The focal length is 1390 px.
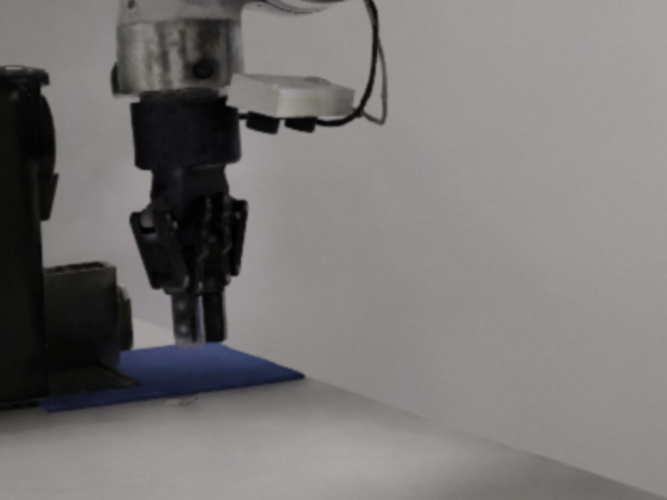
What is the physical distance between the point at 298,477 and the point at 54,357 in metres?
0.455

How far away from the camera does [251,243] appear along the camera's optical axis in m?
1.884

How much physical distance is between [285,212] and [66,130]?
31.8 cm

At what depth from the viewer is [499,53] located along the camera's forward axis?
6.626 feet

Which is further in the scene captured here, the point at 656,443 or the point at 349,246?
the point at 656,443

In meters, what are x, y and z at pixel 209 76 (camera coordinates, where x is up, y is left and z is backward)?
(0.116, 0.083, -0.931)

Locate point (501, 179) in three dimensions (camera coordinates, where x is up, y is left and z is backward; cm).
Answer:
(10.3, -24.5, -202.9)

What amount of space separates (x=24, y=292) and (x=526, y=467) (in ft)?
1.465

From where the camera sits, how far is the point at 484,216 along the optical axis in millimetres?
2021

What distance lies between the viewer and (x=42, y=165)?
41.01 inches

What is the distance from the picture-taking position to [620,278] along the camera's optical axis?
2.116m

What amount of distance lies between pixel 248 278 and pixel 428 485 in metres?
1.182

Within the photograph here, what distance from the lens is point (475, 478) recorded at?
0.724 m

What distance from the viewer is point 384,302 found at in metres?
1.965

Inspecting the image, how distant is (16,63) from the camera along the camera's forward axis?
1.754m
